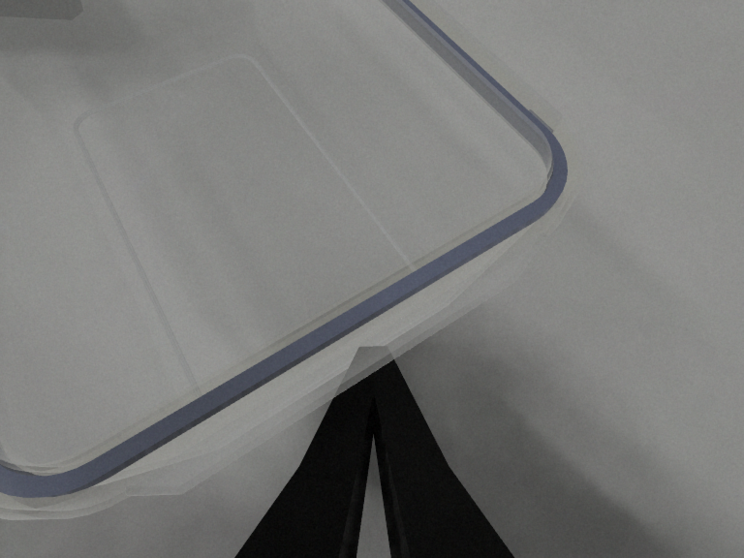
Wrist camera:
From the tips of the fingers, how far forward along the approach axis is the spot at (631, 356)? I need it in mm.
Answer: The spot at (631, 356) is 26 millimeters ahead.
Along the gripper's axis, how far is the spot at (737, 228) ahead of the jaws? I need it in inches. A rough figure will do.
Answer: The spot at (737, 228) is 3 inches ahead.
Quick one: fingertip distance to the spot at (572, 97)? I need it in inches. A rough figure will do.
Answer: 7 inches from the fingertips.
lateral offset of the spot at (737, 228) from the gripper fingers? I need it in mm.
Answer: Approximately 151 millimeters to the right.
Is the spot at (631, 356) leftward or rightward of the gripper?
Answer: Going by the photo, right.
